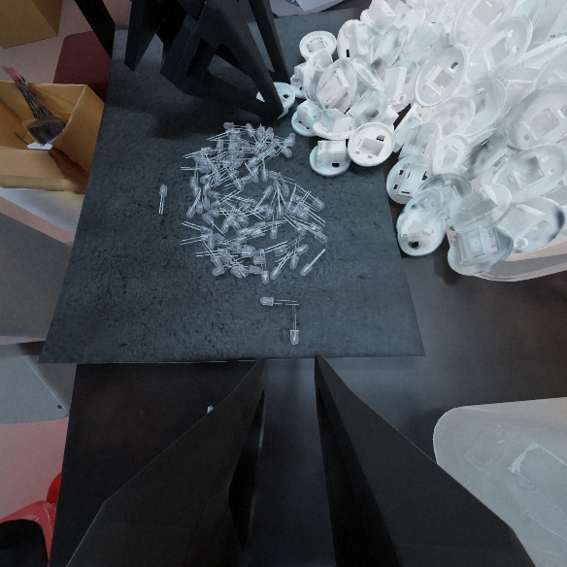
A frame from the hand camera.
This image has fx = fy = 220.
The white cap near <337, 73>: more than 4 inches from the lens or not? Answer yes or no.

yes

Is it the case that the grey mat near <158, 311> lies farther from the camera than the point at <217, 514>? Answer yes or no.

yes

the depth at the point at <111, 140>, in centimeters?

20.3 centimeters

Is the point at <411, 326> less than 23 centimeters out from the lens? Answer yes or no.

yes

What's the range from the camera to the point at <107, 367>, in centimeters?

15.3 centimeters

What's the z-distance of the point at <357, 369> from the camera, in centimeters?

14.7 centimeters

